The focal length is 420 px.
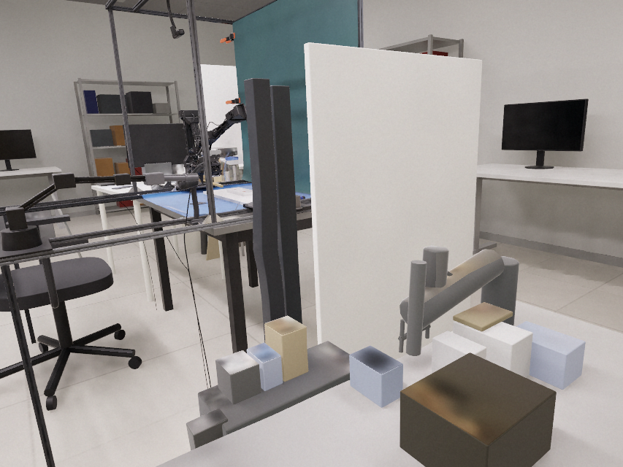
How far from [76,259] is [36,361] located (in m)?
0.504

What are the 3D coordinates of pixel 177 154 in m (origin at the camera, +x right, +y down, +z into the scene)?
(-1.044, -0.617, 3.320)

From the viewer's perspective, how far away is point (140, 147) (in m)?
3.161

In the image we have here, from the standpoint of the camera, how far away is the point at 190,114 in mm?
2448

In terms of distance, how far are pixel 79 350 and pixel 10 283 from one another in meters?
0.905

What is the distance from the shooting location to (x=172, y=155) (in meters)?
3.300

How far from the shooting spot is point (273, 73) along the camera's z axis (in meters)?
2.393

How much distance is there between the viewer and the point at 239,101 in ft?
9.099

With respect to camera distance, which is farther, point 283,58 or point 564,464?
point 283,58

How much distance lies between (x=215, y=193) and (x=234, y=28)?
3.698 feet

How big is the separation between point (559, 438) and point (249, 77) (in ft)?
8.121

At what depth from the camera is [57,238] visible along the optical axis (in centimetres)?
143.8

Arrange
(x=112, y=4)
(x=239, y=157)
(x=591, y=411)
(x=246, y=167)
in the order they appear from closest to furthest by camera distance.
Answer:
(x=591, y=411) < (x=112, y=4) < (x=246, y=167) < (x=239, y=157)

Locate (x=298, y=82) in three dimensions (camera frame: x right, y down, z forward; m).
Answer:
(-0.068, -0.789, 2.214)

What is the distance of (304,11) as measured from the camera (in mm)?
2070

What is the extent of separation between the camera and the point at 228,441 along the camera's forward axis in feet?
2.272

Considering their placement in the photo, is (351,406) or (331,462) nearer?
(331,462)

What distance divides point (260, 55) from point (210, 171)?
125.4cm

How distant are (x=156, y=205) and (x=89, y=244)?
2.740ft

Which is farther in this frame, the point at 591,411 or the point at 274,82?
the point at 274,82

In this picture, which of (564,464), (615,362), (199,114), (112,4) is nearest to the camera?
(564,464)

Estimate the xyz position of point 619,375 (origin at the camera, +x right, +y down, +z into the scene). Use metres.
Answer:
(0.606, 0.279, 0.816)

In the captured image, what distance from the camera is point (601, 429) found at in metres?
0.678
